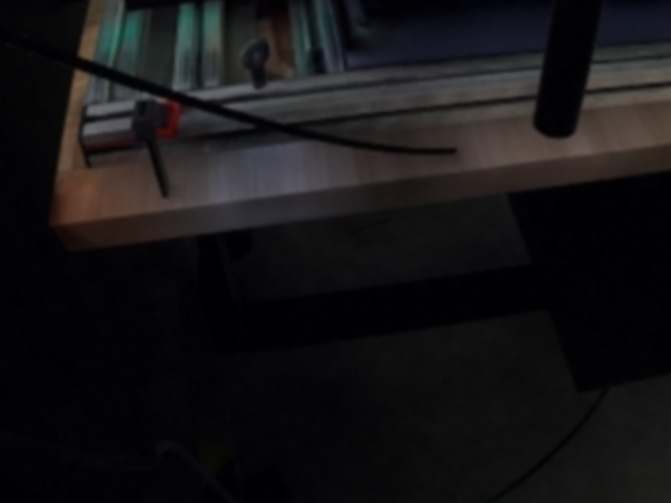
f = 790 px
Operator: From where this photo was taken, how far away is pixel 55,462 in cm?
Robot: 76.0
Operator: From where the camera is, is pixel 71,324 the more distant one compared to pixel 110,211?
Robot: Yes
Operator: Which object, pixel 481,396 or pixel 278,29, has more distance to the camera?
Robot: pixel 481,396
